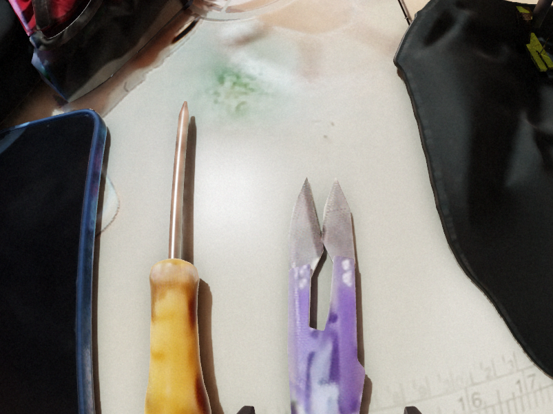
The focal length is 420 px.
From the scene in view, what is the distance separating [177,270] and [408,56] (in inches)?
5.59

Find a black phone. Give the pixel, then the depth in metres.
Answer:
[43,399], 0.144 metres

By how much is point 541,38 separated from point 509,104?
6.3cm

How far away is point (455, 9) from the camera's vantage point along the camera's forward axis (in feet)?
0.653

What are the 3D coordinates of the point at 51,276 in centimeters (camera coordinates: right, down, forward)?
(-9.9, 3.0, 16.4)

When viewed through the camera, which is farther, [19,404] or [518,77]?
[518,77]

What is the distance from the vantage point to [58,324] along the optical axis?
6.14 inches

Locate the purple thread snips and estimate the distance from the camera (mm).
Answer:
(332, 379), 137 mm

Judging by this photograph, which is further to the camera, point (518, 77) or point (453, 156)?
point (518, 77)

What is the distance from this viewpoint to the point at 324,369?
0.456 ft

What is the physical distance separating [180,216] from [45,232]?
0.225 feet

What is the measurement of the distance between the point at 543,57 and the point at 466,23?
47 millimetres

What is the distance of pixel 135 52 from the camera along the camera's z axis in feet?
0.718

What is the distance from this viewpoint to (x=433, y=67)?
0.580 feet

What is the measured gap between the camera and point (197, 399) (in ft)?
0.434

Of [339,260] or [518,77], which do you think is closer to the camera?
[339,260]

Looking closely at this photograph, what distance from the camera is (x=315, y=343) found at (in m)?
0.144

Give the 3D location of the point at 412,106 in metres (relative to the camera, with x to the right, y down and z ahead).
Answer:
(0.061, -0.046, 0.180)

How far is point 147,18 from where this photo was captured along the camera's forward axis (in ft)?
0.689
